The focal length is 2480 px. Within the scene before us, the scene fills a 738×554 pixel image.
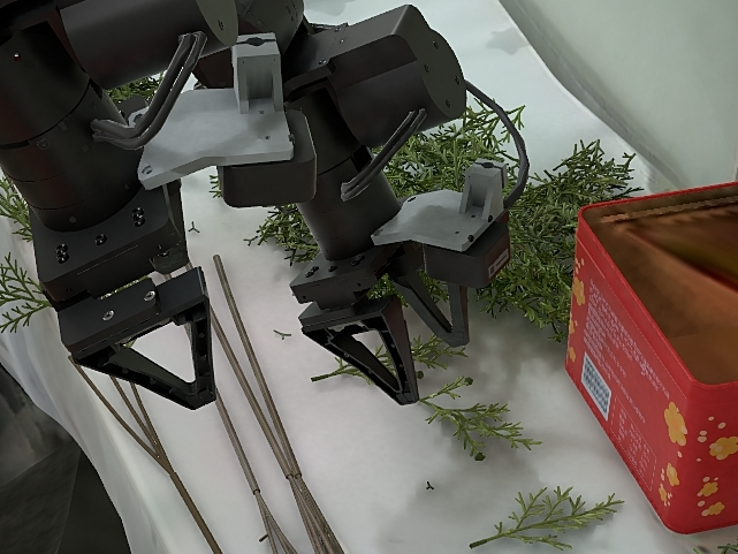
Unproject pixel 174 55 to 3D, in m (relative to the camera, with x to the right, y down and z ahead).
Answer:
(-0.080, -0.091, 1.026)

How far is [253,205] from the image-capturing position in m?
1.110

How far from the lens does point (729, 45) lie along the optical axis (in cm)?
173.5

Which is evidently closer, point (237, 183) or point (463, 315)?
point (237, 183)

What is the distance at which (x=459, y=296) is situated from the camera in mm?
1576

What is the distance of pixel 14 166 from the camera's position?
3.556 feet

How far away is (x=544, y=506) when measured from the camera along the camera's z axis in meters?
1.532

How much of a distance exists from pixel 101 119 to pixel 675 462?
21.49 inches

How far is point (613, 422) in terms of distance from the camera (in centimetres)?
158.5

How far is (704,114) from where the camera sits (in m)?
1.789

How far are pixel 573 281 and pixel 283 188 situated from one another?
1.743 feet

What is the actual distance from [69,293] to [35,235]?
1.49 inches

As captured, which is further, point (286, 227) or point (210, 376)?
point (286, 227)

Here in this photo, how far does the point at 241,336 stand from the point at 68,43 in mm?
621

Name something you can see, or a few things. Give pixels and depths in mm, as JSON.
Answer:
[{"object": "bare brown branch", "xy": [309, 516], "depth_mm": 1511}]

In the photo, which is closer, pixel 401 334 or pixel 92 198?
pixel 92 198

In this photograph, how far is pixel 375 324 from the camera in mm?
1511

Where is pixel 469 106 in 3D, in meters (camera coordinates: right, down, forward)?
(0.073, -0.124, 1.803)
